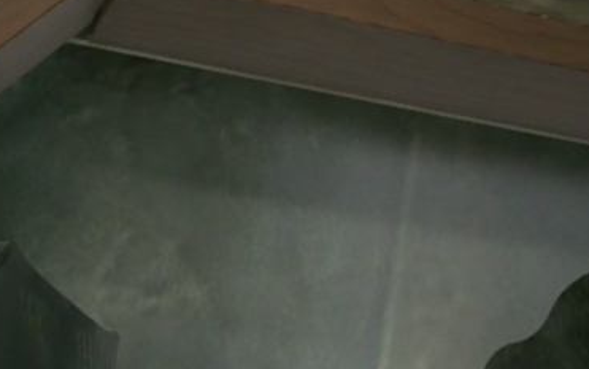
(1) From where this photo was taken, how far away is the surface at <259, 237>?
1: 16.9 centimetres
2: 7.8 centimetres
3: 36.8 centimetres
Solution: 1: 16.9 centimetres
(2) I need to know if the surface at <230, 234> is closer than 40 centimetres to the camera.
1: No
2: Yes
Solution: 2: Yes
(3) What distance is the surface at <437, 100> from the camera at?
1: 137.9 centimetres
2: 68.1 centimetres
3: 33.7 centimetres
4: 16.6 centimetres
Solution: 4: 16.6 centimetres
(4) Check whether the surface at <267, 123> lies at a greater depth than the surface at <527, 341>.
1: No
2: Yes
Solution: 2: Yes
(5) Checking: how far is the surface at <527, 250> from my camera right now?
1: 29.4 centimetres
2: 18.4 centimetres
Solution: 2: 18.4 centimetres
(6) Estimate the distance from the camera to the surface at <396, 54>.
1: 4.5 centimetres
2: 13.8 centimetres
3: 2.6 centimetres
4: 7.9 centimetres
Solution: 2: 13.8 centimetres
